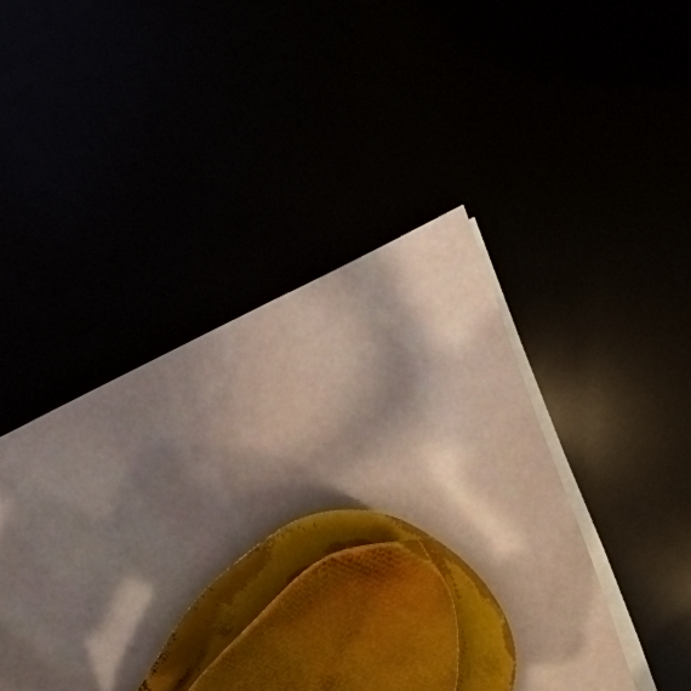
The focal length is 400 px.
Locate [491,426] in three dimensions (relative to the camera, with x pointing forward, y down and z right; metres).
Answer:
(0.080, 0.017, 0.025)

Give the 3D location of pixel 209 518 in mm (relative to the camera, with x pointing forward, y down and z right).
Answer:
(67, 33, -27)

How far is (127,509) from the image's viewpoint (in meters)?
0.06

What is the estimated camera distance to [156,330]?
7.2 cm

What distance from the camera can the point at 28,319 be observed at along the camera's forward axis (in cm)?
6.7

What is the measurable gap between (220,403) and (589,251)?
74mm

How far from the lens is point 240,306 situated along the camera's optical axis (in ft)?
0.25

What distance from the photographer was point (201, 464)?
2.63 inches

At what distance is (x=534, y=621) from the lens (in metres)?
0.08

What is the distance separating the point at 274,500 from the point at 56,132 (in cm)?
7.5

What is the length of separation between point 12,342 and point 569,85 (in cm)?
10.9

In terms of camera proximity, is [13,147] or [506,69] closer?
[13,147]

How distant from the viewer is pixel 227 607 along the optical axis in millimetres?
54

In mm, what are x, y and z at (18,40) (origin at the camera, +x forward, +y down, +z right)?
(72, -49, -56)

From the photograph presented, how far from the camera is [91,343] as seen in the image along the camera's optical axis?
69 mm

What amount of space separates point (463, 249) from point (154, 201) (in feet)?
0.18

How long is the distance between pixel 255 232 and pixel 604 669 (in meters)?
0.11

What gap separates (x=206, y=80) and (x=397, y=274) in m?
0.05

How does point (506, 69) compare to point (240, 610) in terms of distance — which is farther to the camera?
point (506, 69)

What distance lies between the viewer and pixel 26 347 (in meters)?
0.07
